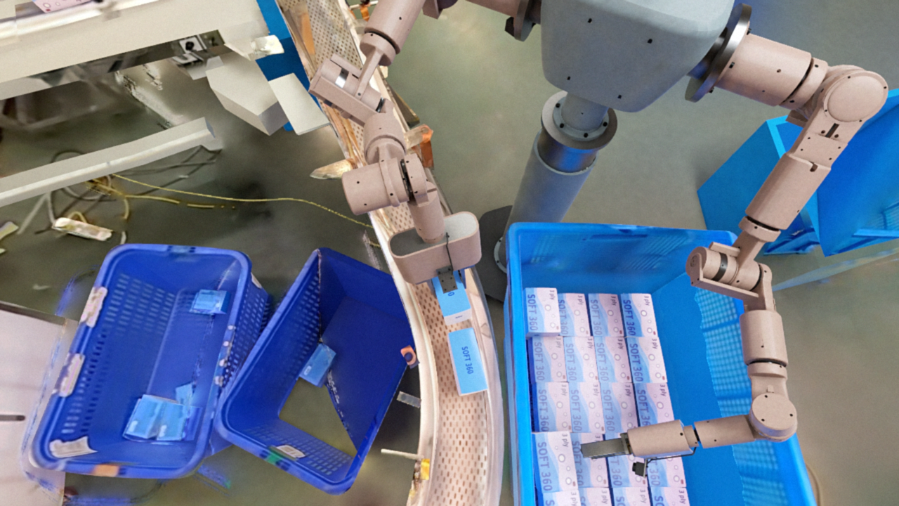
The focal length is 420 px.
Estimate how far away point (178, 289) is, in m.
1.775
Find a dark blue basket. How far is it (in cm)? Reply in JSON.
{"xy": [362, 339], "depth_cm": 173.0}
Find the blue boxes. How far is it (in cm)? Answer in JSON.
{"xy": [161, 426], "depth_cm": 151.2}
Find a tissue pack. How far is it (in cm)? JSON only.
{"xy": [607, 307], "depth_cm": 120.3}
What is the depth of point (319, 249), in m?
1.507
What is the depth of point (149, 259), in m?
1.548
